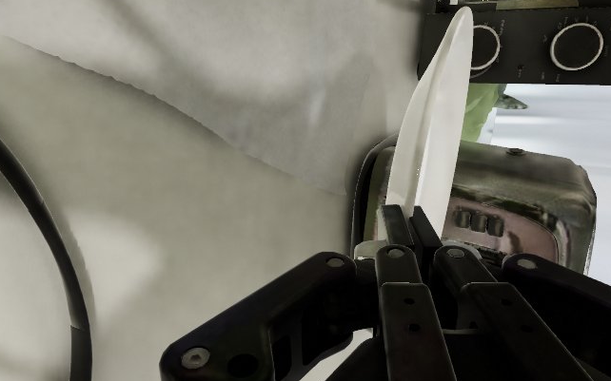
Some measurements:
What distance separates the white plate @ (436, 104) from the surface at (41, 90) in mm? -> about 203 mm
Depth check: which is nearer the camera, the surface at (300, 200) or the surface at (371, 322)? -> the surface at (371, 322)
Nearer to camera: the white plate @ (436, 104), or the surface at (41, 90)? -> the surface at (41, 90)
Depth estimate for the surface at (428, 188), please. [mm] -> about 284 mm
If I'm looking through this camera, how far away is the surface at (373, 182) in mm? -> about 342 mm
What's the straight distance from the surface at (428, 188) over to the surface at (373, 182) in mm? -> about 65 mm
